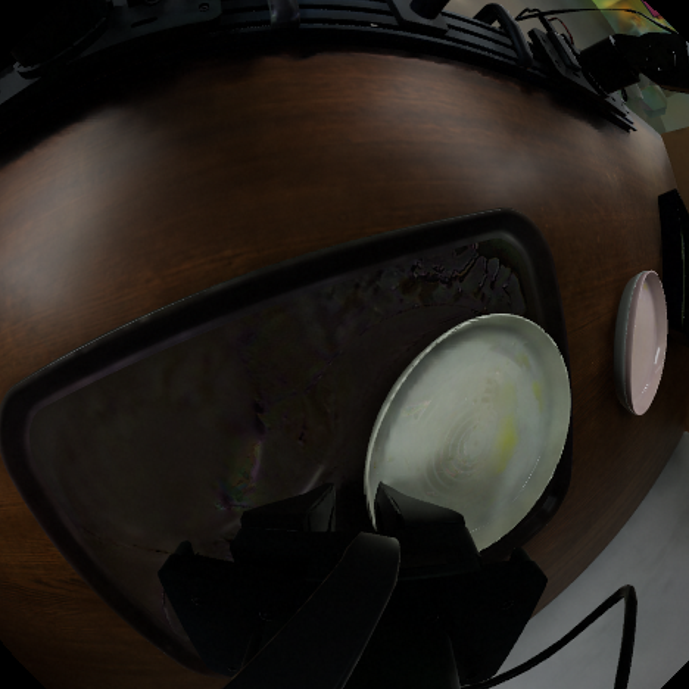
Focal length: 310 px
farther target (the plate at column 620, row 348, point column 211, row 261)	the plate at column 620, row 348
depth at point column 526, row 112	0.205 m
point-to-point distance point column 65, row 349–the plate at column 620, row 348	0.468 m
point column 65, row 349 depth (from camera)	0.127 m
point column 555, row 327 vs point column 133, row 270 nearer camera	point column 133, row 270
point column 256, row 455 depth	0.162 m
